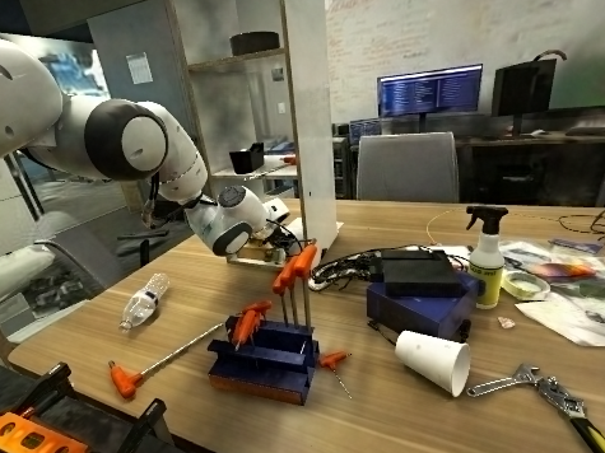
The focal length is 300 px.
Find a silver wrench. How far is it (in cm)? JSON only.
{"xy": [485, 388], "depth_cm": 52.1}
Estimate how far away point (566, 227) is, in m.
1.037
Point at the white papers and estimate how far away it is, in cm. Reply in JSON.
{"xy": [564, 316], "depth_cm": 65.8}
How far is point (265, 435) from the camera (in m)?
0.490
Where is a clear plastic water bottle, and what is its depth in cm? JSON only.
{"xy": [130, 316], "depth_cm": 73.9}
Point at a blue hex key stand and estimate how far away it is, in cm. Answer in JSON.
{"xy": [282, 379], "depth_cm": 54.4}
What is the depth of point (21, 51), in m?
0.306
